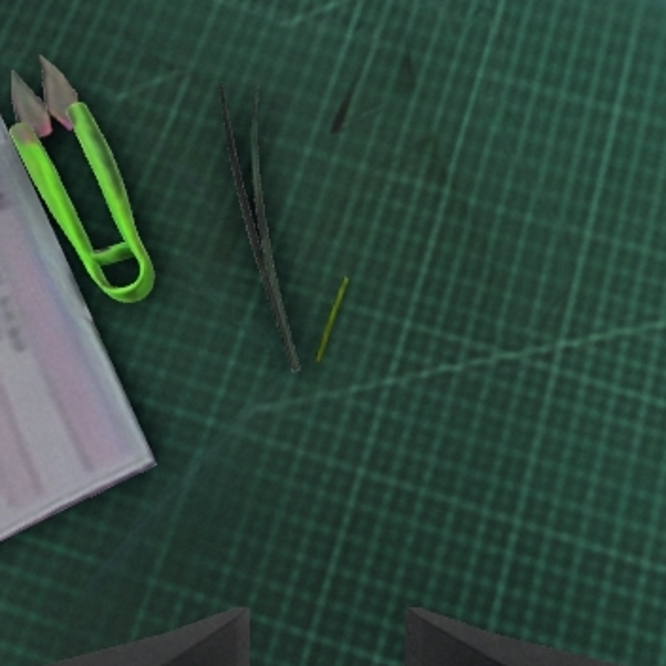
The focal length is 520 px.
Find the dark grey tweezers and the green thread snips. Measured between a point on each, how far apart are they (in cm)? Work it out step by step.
Dark grey tweezers: at (286, 335), depth ~ 16.3 cm
Green thread snips: at (50, 190), depth ~ 16.8 cm
Gap across the image ~ 9.1 cm
Depth gap = 16.8 - 16.3 = 0.5 cm
Total distance = sqrt(gap across the image**2 + depth gap**2) = sqrt(9.1**2 + 0.5**2) = 9.1 cm
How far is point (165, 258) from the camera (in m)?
0.175
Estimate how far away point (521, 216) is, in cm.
18.0
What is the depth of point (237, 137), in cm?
18.3
